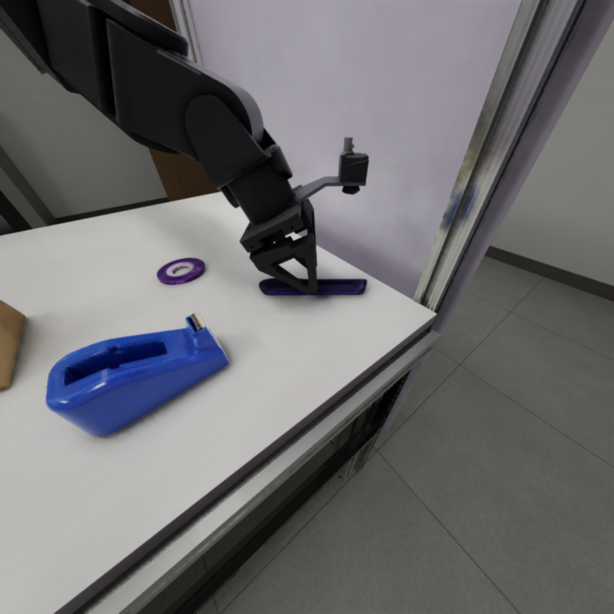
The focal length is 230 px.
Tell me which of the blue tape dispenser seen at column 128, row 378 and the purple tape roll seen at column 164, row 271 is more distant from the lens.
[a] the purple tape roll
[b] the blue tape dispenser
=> [a]
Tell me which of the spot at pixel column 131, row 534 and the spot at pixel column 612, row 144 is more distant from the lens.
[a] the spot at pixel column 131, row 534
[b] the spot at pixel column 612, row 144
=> [b]
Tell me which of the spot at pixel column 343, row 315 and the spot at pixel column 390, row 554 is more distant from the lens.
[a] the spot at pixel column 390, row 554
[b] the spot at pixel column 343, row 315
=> [a]
